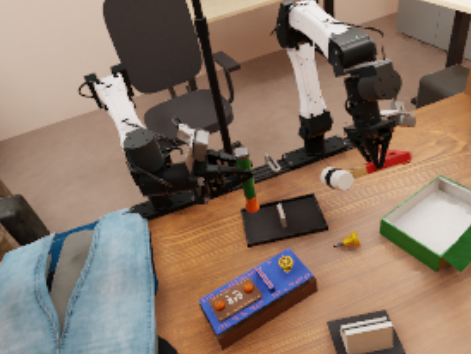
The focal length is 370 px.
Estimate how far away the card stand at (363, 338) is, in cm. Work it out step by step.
True span ≈ 12.3 cm
Opposite edges: (333, 345), (396, 332)
Apparent span = √((396 - 333)² + (345 - 332)²) = 64 px
Distance = focal length × true span / apparent span = 370 × 12.3 / 64 = 71.1 cm
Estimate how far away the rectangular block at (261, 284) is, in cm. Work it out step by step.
True span ≈ 23.2 cm
Opposite edges: (208, 317), (302, 261)
Apparent span = √((302 - 208)² + (317 - 261)²) = 109 px
Distance = focal length × true span / apparent span = 370 × 23.2 / 109 = 78.8 cm
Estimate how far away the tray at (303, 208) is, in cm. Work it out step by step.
True span ≈ 21.0 cm
Opposite edges: (244, 228), (321, 211)
Apparent span = √((321 - 244)² + (228 - 211)²) = 79 px
Distance = focal length × true span / apparent span = 370 × 21.0 / 79 = 98.4 cm
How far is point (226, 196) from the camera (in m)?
1.107
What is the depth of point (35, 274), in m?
0.968
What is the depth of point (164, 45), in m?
2.086
